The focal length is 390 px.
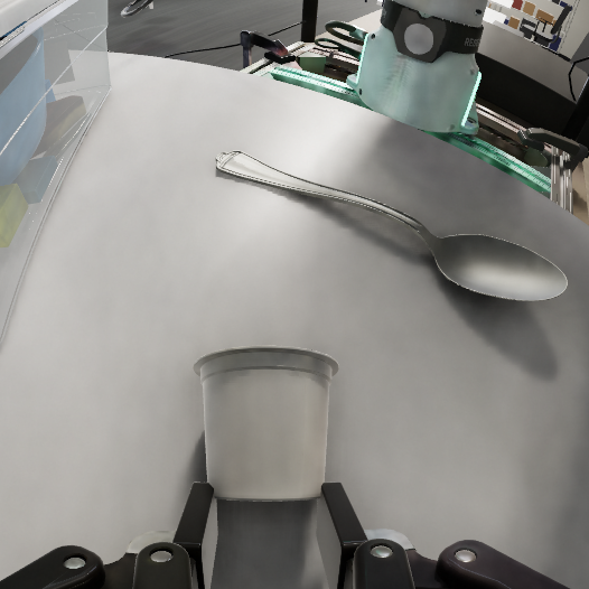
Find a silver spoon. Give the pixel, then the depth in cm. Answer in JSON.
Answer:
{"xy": [484, 270], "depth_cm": 20.4}

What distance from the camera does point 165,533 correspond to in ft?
0.27

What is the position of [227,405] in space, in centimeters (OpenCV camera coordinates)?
(-1.9, 3.2, 11.0)

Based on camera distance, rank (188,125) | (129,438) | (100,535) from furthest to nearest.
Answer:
1. (188,125)
2. (129,438)
3. (100,535)

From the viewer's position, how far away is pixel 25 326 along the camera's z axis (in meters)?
0.16

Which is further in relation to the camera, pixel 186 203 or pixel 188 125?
pixel 188 125

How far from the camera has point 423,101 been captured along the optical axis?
41.0cm

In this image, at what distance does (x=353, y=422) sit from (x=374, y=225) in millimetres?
115

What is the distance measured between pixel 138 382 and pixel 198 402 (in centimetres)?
2.8

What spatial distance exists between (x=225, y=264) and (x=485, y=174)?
0.21 metres

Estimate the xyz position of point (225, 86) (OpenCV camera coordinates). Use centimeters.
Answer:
(-5.6, -18.5, 31.2)

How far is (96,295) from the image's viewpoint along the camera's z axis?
0.18m

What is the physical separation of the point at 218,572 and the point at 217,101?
0.32m

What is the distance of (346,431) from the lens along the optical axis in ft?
0.49

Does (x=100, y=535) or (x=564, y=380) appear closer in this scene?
(x=100, y=535)

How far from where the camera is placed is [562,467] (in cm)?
14.6

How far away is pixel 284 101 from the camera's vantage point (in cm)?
30.0

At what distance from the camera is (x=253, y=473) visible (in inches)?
3.96
